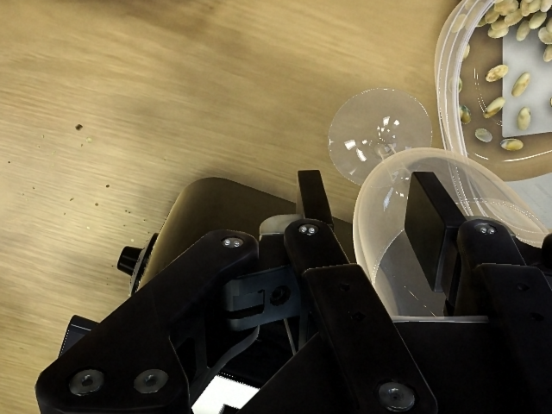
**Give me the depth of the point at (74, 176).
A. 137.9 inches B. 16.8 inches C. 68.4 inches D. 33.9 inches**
B

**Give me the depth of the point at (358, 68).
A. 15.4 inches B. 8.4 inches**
A

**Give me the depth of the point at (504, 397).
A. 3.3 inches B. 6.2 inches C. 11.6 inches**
A

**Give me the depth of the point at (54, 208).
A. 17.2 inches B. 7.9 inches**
A

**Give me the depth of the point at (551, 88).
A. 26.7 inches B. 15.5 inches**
B

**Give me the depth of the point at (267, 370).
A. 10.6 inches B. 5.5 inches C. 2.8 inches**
A

